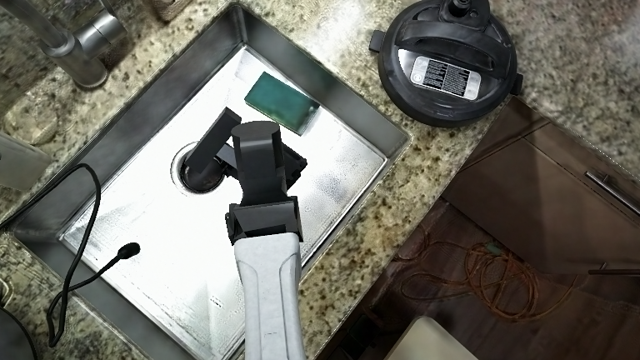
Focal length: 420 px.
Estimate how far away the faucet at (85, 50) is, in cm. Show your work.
Real span ~ 10.6 cm
Endpoints: (59, 66), (124, 27)
Span in pixels = sqrt((124 - 59)**2 + (66 - 27)**2) = 76 px
Depth = focal length * real span / span in pixels = 420 * 10.6 / 76 = 58.6 cm
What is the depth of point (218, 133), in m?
0.540
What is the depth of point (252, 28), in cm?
79.8
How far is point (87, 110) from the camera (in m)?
0.666
